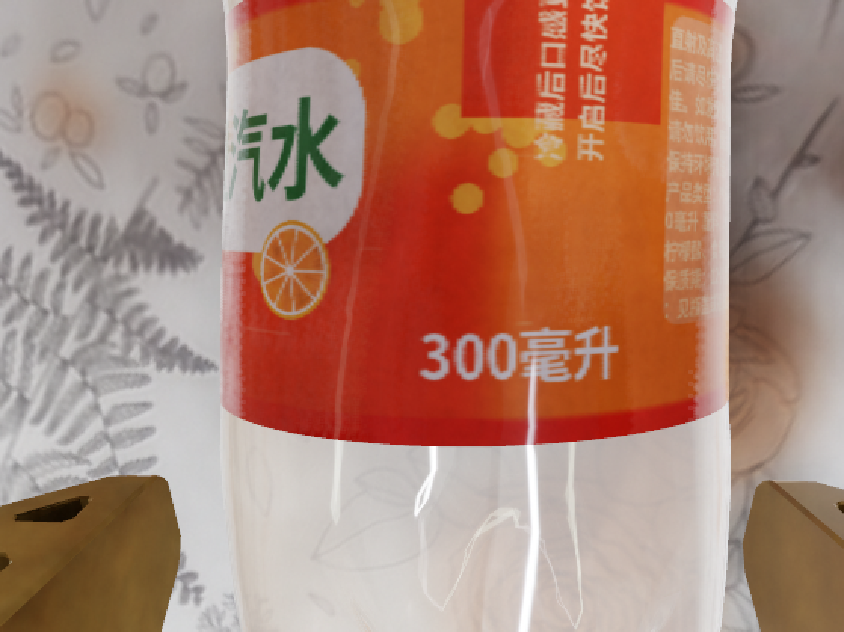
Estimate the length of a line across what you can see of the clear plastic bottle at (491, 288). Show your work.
Actual size ≈ 5.1 cm
Opposite edges: (220, 288), (729, 288)
Apparent size = 729 - 220 = 509 px
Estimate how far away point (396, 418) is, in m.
0.069
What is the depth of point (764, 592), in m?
0.091
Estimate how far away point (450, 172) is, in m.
0.067
